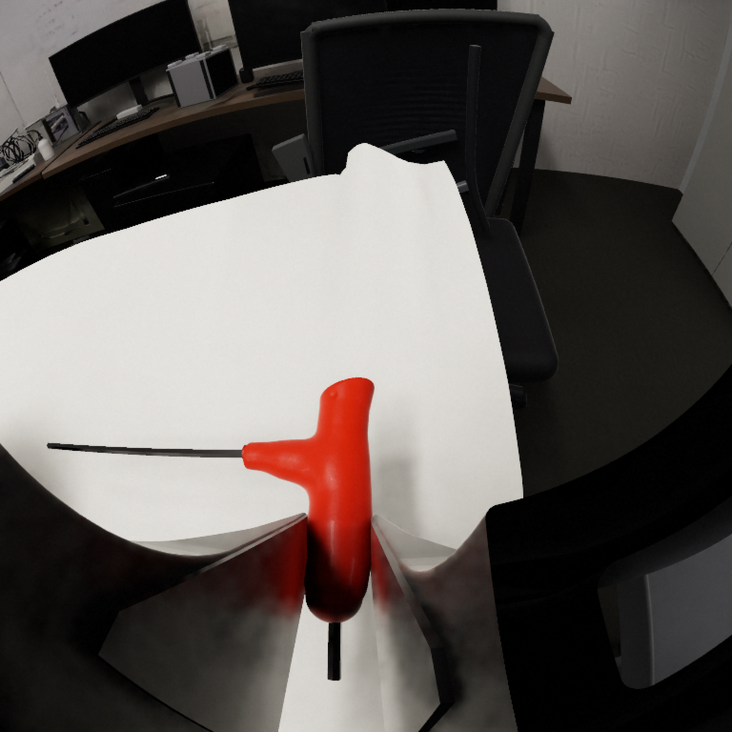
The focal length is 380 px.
Operator: Estimate the distance from the camera to the keyboard at (127, 123). Give it in cm.
Robot: 120.0 centimeters
Operator: What depth would a depth sensor at the camera report for the spot at (530, 233)? Give it in cm.
Robot: 155.8 centimeters
Operator: Tell which is farther away: the spot at (418, 722) or the spot at (576, 297).
Robot: The spot at (576, 297)
